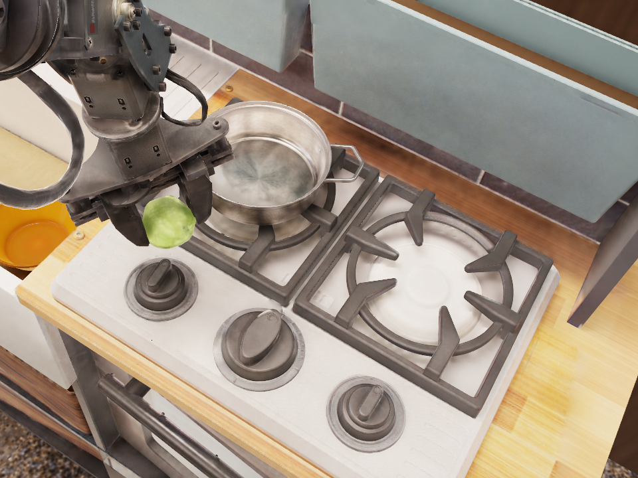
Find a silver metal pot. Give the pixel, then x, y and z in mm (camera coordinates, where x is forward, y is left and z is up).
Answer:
(267, 148), at (542, 38, 68)

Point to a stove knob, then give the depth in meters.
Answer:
(246,340), 0.446 meters

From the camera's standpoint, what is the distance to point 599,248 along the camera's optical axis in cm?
55.5

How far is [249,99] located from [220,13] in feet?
0.281

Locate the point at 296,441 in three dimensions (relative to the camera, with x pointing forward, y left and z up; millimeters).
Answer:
(439, 14, -122)

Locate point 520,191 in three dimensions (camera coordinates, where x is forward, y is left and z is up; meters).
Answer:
(0.568, -0.154, 0.037)

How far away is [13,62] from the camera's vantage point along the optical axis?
219 mm

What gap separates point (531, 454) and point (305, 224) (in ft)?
0.705

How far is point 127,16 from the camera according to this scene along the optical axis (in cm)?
29.5

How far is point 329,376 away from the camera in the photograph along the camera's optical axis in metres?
0.463

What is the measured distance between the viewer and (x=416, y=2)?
487 mm

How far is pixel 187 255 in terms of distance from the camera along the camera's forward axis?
1.653 ft

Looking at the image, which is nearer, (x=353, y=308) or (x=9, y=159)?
(x=353, y=308)

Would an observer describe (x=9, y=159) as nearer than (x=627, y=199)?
No

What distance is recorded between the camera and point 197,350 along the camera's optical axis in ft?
1.520

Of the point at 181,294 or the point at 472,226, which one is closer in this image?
the point at 181,294

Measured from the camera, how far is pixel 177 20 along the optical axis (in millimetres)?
588

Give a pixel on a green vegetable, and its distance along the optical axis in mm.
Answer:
(176, 226), 428 mm

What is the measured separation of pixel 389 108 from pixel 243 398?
9.14 inches

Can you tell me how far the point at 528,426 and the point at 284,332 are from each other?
6.58 inches
